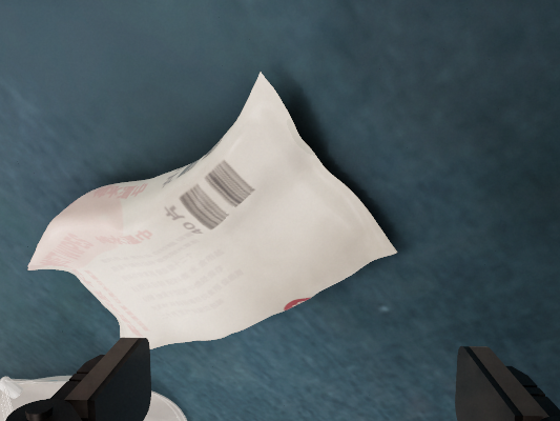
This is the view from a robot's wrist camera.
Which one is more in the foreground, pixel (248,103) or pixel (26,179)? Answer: pixel (248,103)
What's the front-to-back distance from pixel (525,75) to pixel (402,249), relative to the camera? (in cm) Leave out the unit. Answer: 5.1
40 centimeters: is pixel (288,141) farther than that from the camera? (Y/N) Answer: N.
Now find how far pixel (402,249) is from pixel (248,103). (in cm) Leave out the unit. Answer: 9.4
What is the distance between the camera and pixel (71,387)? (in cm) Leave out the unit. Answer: 11.9
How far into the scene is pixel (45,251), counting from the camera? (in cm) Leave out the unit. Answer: 23.6
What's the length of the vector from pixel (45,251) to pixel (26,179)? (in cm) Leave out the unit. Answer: 5.5
